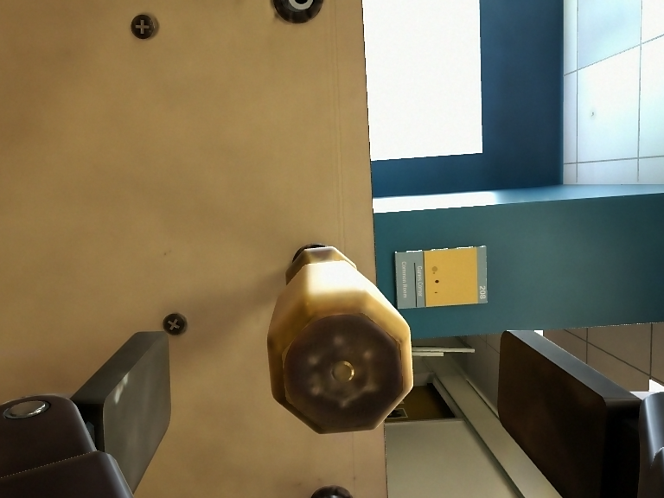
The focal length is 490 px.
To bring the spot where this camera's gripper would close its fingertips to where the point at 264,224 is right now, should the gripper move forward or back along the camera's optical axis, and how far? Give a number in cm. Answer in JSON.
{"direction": "forward", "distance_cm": 16.1}

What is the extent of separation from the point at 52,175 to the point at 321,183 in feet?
0.503

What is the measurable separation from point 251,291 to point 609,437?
0.742 feet

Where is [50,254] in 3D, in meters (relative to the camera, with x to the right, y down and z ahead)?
(-0.163, 0.003, 0.273)

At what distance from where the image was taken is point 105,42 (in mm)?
262

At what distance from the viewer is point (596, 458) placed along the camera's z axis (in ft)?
0.253

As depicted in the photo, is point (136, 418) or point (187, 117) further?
point (187, 117)

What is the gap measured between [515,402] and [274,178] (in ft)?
0.656

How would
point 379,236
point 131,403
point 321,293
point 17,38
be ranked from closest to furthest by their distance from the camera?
point 131,403 < point 321,293 < point 17,38 < point 379,236

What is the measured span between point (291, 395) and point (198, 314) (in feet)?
0.603

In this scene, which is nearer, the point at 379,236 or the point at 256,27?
the point at 256,27

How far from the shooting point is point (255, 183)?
0.277m

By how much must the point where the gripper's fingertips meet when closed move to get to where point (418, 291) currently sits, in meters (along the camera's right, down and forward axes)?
(0.340, 0.142, 1.848)

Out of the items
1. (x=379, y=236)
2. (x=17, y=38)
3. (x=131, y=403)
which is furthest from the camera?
(x=379, y=236)

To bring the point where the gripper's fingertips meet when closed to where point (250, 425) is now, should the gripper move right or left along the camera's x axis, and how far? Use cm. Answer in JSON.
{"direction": "left", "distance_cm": 5.0}

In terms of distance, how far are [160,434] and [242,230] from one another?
18.7cm

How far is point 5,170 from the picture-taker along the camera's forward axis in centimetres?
26.6

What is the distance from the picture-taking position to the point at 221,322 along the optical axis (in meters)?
0.284

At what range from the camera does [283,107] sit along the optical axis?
273 millimetres

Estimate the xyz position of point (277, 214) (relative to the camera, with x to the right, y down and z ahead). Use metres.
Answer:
(-0.031, -0.020, 0.279)

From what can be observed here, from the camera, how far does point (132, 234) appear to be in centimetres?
27.5

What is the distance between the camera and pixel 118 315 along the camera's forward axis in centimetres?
27.9

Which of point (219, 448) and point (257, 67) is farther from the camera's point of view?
point (219, 448)

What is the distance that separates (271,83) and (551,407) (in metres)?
0.229

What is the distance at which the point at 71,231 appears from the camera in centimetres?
27.2

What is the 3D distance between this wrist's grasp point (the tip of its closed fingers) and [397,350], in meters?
0.016

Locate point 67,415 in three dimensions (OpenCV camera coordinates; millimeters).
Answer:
(-33, 21, 59)
